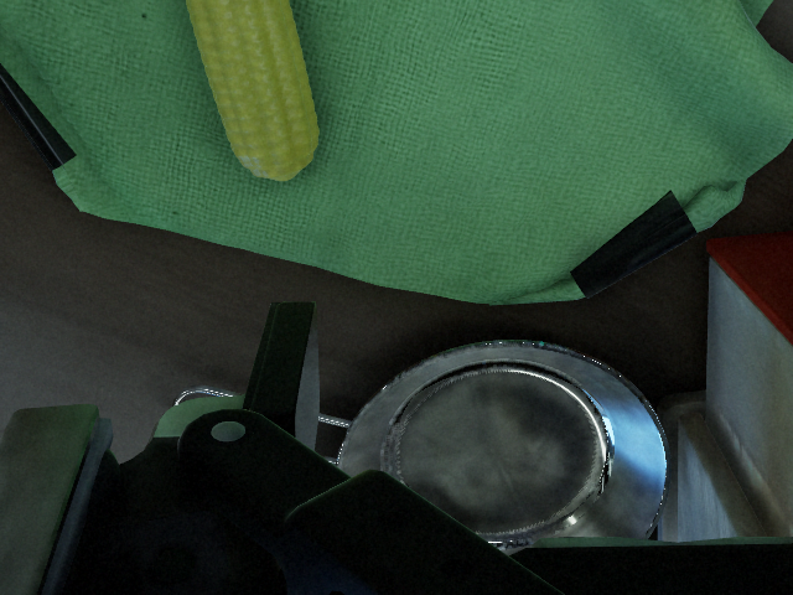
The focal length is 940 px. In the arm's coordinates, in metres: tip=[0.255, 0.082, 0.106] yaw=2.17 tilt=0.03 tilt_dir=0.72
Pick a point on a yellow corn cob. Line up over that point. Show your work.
Yellow corn cob: pixel (260, 94)
Going straight down, the gripper lands at: (473, 79)
Error right in the picture ≈ -0.071 m
Error up in the picture ≈ 0.002 m
Picture right, in the arm's axes = (cos(yaw), sin(yaw)) = (cos(2.17), sin(2.17)) = (-0.564, 0.826)
Picture up, in the arm's axes = (-sin(yaw), cos(yaw)) = (-0.826, -0.564)
Move = error right · picture right + error up · picture up = -0.071 · (-0.564, 0.826) + 0.002 · (-0.826, -0.564) = (0.038, -0.060) m
New position = tip + move = (0.255, 0.082) + (0.038, -0.060) = (0.293, 0.022) m
Distance to move = √(0.038² + (-0.060)²) = 0.071 m
Lined up already (within 0.02 m)? 0.071 ≥ 0.02, so no
